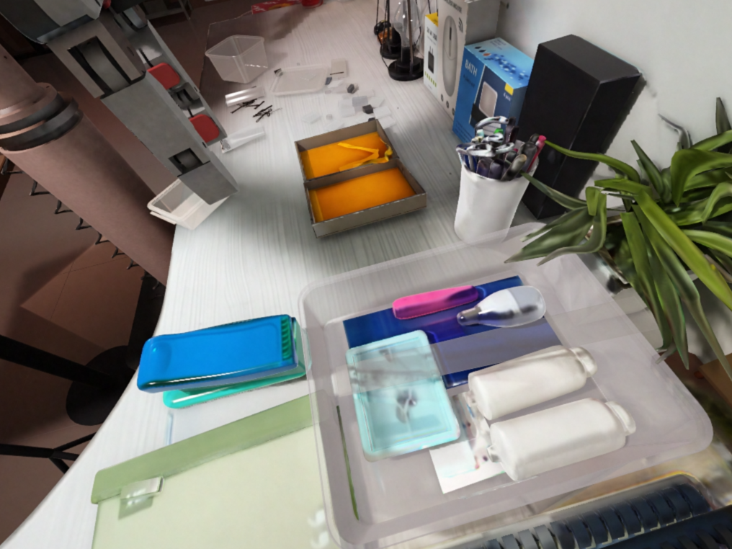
Relative to the camera, the light bulb at (512,305) sits at a depth of 339mm.
The range from the camera to the green plant at (661,273) is 248mm.
The z-distance from the camera to the rectangular box at (369,170) is 551mm.
Judging by eye, the white bottle at (509,385) is 296mm from the camera.
Point (140,339) appears at a camera distance of 1008mm.
The nearer to the camera, of point (157,416) and point (501,536), is point (501,536).
The depth of point (466,11) is 467mm.
